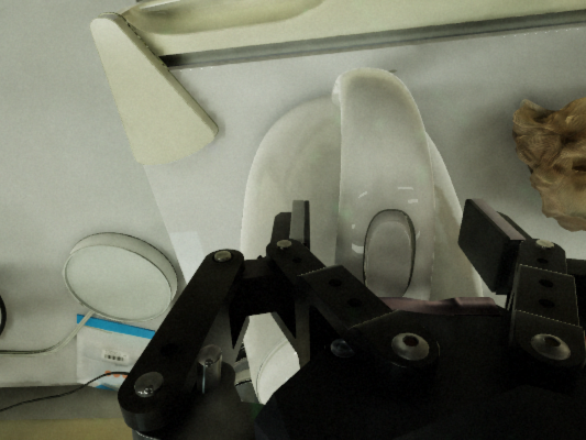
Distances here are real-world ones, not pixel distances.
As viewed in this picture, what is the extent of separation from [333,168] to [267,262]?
107mm

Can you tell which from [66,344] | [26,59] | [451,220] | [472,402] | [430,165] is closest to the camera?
[472,402]

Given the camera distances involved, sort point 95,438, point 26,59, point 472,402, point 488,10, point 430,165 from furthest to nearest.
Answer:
point 95,438 > point 26,59 > point 488,10 > point 430,165 > point 472,402

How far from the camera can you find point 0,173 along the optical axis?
51.8 centimetres

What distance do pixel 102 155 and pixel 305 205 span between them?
0.421 m

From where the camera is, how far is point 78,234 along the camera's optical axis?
572 mm

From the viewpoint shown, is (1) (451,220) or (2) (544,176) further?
(2) (544,176)

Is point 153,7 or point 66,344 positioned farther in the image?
point 66,344

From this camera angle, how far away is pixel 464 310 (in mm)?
97

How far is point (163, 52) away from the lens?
0.976ft

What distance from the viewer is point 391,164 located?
0.439 feet

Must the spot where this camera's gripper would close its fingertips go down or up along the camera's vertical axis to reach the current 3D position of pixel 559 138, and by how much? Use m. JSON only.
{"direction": "up", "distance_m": 0.055}

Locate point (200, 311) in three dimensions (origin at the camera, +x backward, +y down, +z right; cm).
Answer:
(-9.8, 2.2, -2.3)

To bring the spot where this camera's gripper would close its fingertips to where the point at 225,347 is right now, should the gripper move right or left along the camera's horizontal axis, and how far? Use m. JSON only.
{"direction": "left", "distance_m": 0.057}

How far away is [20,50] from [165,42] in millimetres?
243

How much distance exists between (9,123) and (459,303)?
21.70 inches

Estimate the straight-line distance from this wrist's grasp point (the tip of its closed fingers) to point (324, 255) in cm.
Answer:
3.1

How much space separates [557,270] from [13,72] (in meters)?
0.534

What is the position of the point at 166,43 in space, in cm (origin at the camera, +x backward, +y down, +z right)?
(-29.4, -12.9, -9.3)

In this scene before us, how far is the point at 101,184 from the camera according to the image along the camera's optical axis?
1.709ft

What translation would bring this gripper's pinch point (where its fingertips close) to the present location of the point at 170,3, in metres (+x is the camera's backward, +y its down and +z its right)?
(-0.128, -0.161, -0.131)

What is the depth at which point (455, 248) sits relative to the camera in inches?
7.54

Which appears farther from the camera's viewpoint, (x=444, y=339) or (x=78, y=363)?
(x=78, y=363)

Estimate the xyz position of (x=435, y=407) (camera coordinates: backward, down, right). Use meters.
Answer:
(-0.071, 0.034, 0.026)

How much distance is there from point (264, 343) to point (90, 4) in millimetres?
397

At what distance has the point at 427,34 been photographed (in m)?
0.291

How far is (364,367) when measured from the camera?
0.264 ft
